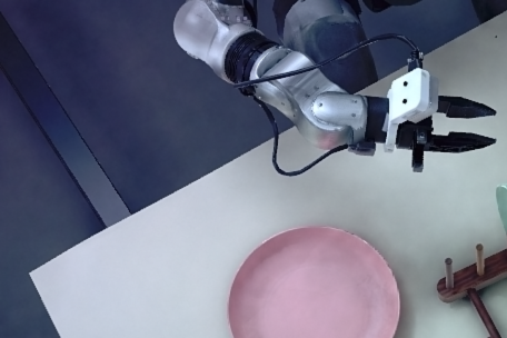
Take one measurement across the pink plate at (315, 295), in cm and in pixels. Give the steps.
Real size ≈ 19.1 cm
Edge pixels: (226, 307), (399, 307)
Size in the image = 399 − 226 = 173 px
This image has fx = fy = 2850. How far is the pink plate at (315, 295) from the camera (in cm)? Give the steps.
Distance from the camera = focal length × real size ÷ size in the image = 2850 × 19.1 ÷ 173 = 314.7 cm
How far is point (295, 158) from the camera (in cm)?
322.1
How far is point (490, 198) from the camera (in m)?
3.197
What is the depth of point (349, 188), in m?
3.207
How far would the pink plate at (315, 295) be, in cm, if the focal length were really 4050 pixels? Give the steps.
Distance from the camera = focal length × real size ÷ size in the image = 4050 × 19.1 ÷ 173 = 447.1 cm
